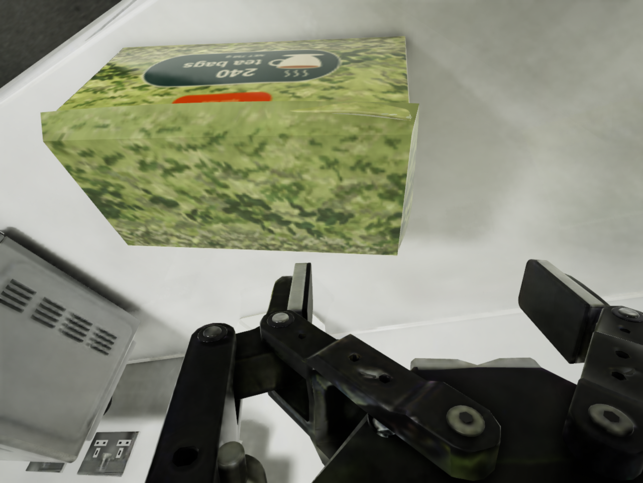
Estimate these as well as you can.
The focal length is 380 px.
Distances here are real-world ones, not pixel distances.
Operator: What is the Euclidean distance between the spot at (182, 384) and the spot at (401, 474)?
Robot: 51 millimetres
Operator: Is it the spot at (401, 474) or the spot at (441, 285) that's farther from the camera?
Robot: the spot at (441, 285)
Operator: Tell me the distance from the viewpoint to the spot at (404, 116).
Robot: 230 millimetres
Operator: What depth would a depth sensor at the camera report for the spot at (431, 230)?
Robot: 480 millimetres
